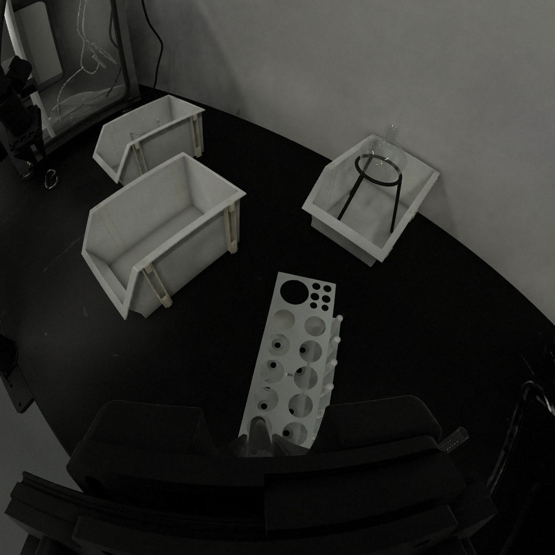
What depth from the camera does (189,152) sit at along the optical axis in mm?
556

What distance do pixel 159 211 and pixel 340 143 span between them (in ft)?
1.290

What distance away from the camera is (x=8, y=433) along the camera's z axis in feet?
2.554

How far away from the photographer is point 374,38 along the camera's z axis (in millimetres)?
337

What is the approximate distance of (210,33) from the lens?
1.681ft

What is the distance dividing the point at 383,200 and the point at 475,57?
33.8 centimetres

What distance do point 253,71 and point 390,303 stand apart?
58.7cm

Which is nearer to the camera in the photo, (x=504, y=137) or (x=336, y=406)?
(x=336, y=406)

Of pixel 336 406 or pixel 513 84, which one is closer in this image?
pixel 336 406

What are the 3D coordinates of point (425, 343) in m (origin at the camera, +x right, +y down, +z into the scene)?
(0.229, 0.102, 0.387)

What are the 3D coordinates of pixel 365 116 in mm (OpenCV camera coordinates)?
(169, -310, 468)

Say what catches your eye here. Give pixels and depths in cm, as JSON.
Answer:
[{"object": "white test tube rack", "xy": [307, 407], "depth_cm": 32.7}, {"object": "black tripod stand", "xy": [356, 184], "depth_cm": 40.1}, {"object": "white bin", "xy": [162, 231], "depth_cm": 45.8}, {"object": "glass tube", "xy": [453, 441], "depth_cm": 19.7}, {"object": "clear glass flask", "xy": [389, 162], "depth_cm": 35.1}]

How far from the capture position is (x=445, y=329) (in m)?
0.402

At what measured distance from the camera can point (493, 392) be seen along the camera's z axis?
0.345 metres

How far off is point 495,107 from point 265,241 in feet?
1.469

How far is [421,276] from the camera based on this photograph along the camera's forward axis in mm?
452

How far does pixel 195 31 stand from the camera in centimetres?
52.8
